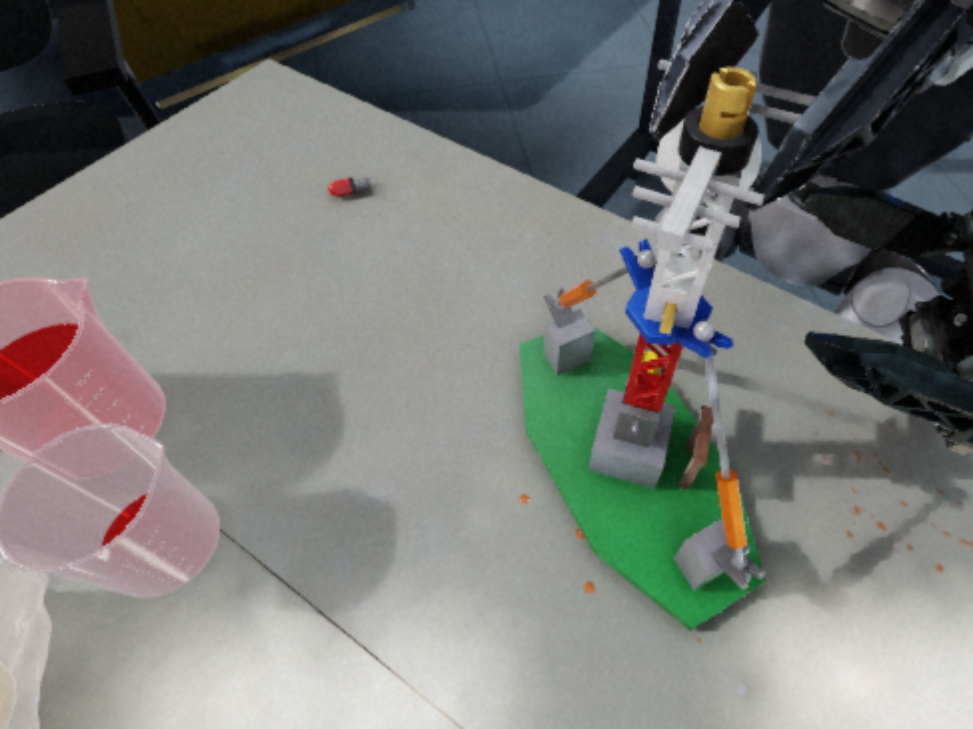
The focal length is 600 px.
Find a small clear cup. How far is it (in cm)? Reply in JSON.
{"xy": [92, 484], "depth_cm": 36.3}
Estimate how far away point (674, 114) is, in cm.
22.3
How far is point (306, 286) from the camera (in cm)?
51.8
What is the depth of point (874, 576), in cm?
38.7
